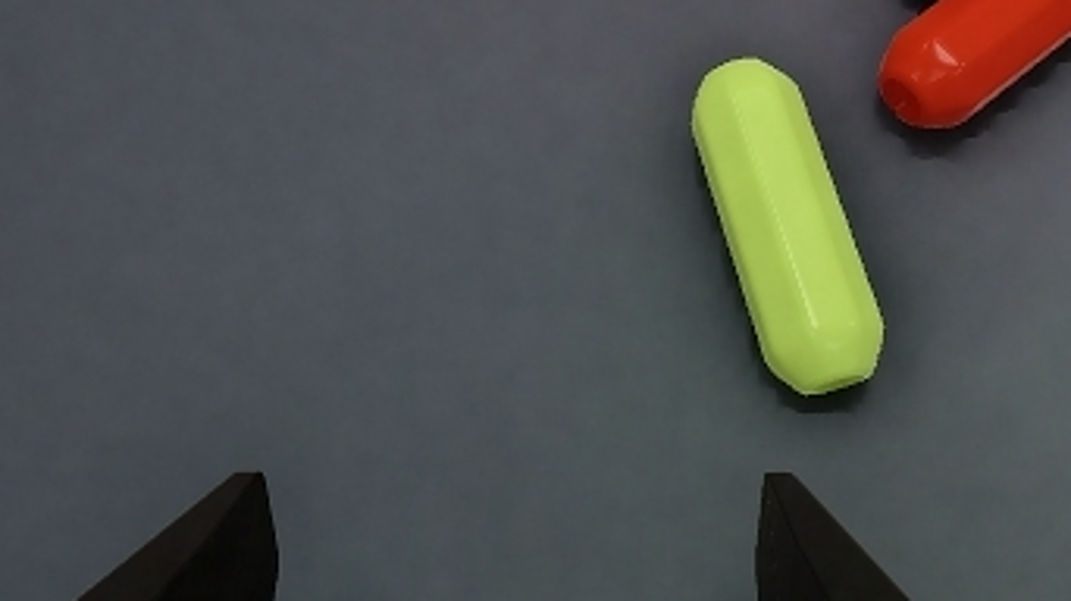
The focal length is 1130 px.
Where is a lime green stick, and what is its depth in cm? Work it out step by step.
Pixel: (731, 114)
Opposite edges: (730, 63), (839, 387)
Apparent size = sqrt((839 - 730)^2 + (387 - 63)^2) = 342 px
Actual size ≈ 5.4 cm
Distance = focal length * actual size / apparent size = 1130 * 5.4 / 342 = 17.8 cm
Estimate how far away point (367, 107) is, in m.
0.200
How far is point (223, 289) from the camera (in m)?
0.187
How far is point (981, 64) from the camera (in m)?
0.182
